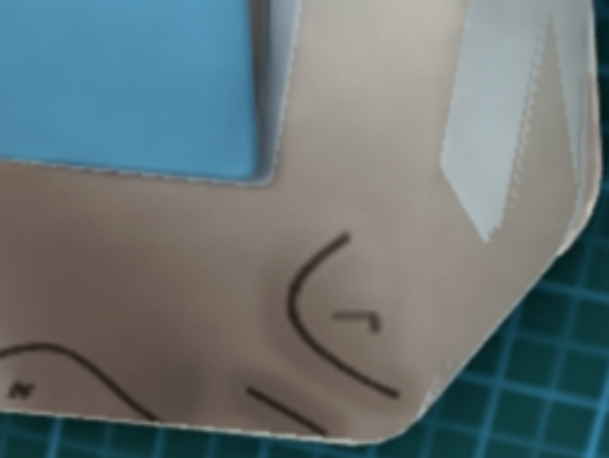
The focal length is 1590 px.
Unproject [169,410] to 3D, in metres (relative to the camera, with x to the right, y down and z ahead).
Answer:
(-0.011, 0.015, 0.135)

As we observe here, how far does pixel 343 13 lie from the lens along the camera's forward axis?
113 millimetres

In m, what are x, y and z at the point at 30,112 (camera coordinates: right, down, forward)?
(-0.021, -0.009, 0.119)

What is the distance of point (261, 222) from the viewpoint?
0.398ft

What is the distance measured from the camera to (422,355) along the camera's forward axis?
130mm

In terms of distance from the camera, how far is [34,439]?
0.500ft

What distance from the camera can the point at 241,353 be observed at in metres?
0.13

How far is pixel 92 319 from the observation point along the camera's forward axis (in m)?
0.13

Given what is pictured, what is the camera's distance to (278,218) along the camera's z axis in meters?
0.12

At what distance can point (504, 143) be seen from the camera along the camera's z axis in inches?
4.91

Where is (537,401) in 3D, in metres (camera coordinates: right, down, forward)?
(0.022, 0.016, 0.152)

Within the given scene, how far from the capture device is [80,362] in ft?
0.43
